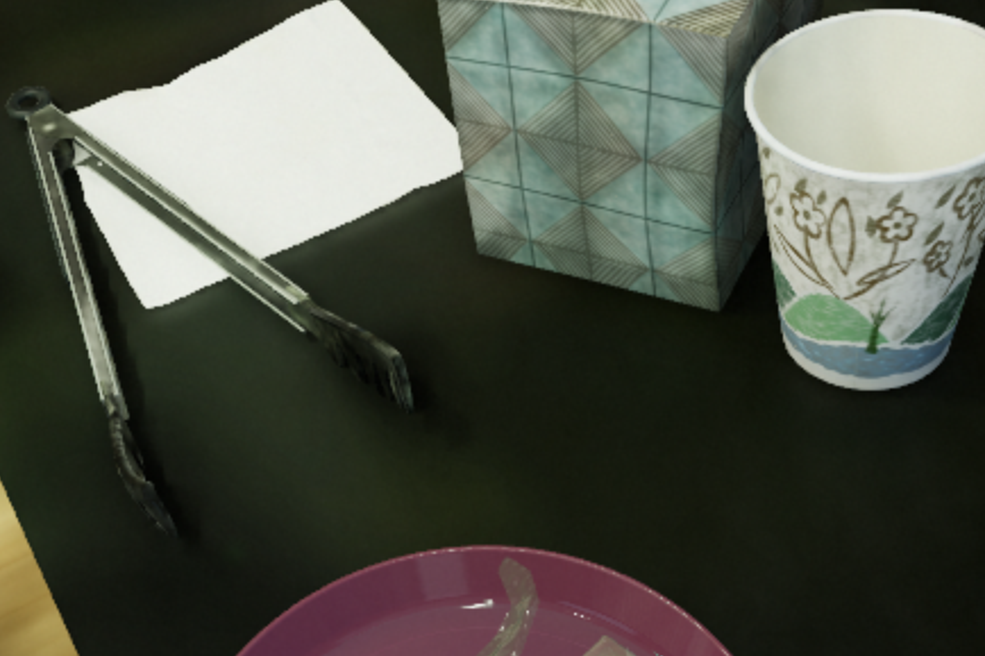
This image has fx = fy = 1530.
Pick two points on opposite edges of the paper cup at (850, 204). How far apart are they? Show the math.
Physical size ≈ 13.0 cm
Edge pixels: (794, 360), (921, 11)
Apparent size = √((921 − 794)² + (360 − 11)²) = 371 px
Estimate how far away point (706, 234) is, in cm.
56.9
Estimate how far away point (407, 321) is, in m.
0.630
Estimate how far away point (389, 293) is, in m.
0.643
